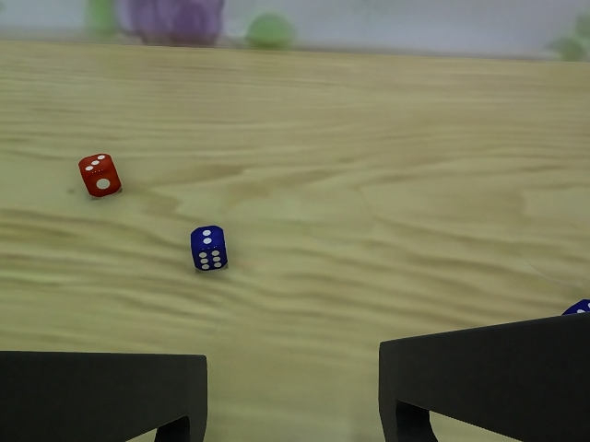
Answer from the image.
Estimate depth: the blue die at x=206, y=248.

Estimated at 15.0 cm.

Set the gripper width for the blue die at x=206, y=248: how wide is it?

Best guess: 1.2 cm.

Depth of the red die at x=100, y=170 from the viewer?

18.1 cm from the camera.

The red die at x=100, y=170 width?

I'd say 1.3 cm.

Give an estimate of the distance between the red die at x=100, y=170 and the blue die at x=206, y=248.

It comes to 6.8 cm.

